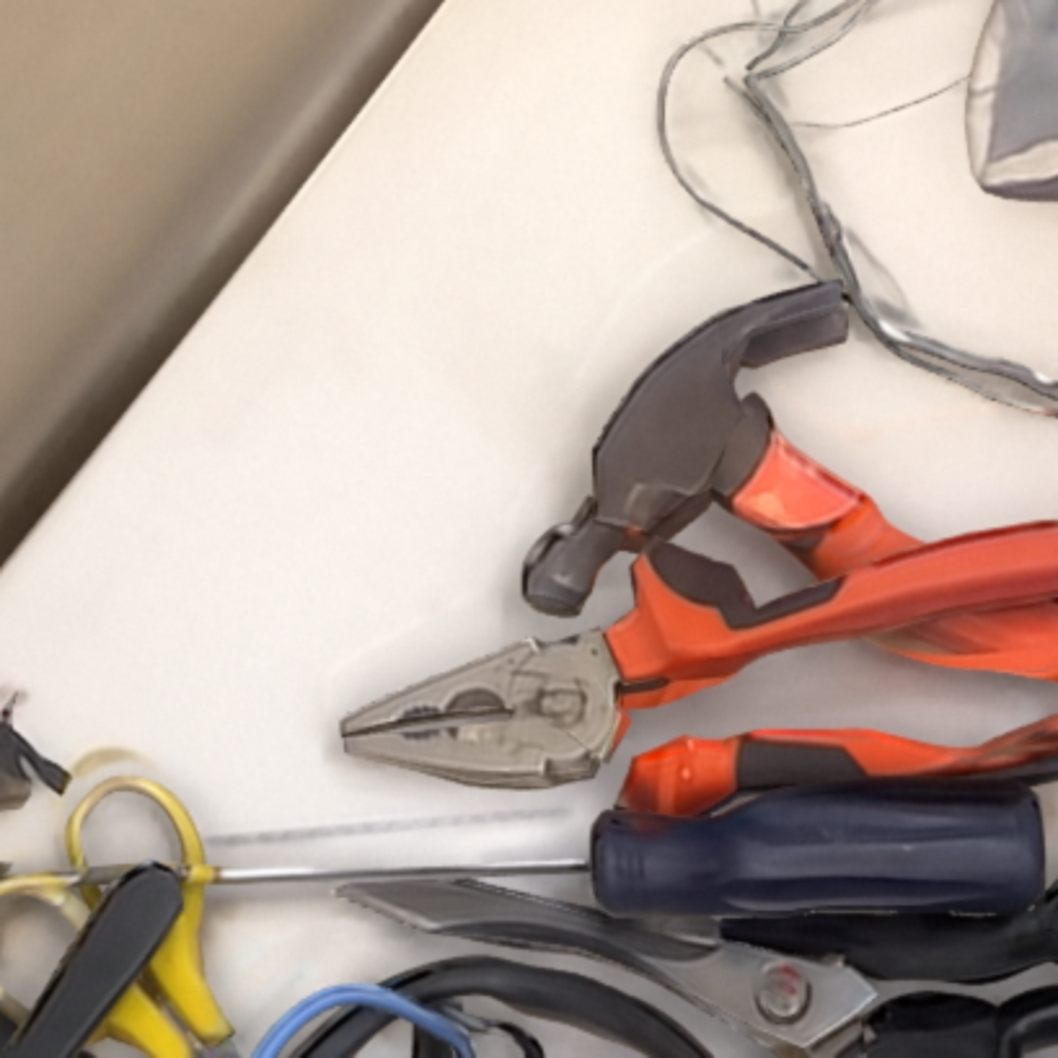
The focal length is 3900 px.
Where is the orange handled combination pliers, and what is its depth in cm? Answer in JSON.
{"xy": [562, 691], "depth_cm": 95.3}
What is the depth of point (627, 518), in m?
0.969
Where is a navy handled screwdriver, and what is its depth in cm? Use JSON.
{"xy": [798, 842], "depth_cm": 91.8}
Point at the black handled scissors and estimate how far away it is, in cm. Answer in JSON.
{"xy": [787, 992], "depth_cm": 92.1}
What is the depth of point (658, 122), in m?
1.035
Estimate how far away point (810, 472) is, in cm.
97.2
